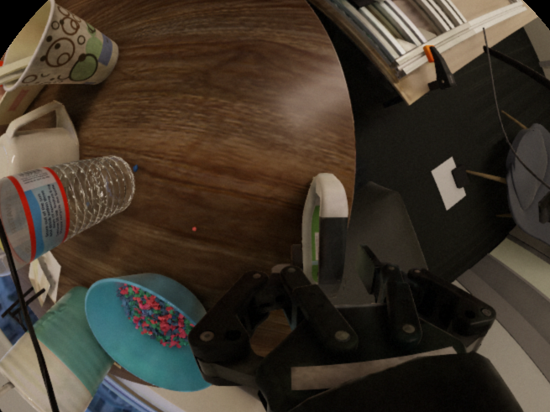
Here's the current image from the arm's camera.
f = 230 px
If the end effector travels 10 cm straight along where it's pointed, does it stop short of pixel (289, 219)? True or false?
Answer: false
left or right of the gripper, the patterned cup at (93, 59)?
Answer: left
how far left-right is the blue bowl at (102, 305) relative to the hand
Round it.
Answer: 25 cm left
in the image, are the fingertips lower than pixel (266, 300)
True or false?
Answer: false
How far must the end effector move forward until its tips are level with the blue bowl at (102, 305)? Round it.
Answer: 1 cm
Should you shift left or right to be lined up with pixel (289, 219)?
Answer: left
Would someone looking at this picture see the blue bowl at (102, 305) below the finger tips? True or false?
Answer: true
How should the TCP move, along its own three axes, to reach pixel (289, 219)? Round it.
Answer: 3 cm left / 1 cm up / 6 cm forward
